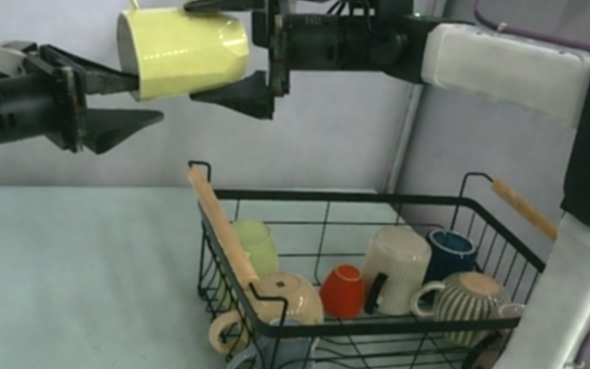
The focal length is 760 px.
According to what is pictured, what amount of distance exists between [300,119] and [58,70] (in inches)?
28.21

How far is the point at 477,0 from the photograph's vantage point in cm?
75.5

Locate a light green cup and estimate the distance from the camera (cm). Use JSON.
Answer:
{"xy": [155, 44], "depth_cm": 72.1}

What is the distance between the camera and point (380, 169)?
59.44 inches

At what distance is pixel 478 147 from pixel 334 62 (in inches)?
21.57

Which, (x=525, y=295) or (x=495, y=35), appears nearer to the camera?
(x=495, y=35)

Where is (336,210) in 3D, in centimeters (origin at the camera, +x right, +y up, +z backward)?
(7.7, -4.9, -137.8)

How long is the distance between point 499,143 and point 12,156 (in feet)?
2.531

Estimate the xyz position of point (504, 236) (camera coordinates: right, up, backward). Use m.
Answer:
(0.295, -0.074, -1.059)

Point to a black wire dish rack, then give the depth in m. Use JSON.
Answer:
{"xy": [218, 221], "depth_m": 0.823}

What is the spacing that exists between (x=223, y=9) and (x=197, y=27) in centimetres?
3.0

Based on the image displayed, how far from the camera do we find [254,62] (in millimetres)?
1311

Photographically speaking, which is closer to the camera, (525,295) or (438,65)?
(438,65)

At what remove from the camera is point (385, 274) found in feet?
3.298

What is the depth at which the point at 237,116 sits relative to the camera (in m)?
1.343

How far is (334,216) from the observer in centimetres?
135.2

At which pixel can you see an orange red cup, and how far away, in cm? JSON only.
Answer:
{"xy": [334, 289], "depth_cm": 100.7}

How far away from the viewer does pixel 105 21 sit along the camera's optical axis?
119.1cm

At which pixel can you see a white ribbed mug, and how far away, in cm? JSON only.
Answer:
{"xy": [387, 252], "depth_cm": 100.8}

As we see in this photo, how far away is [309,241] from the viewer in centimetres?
124.9
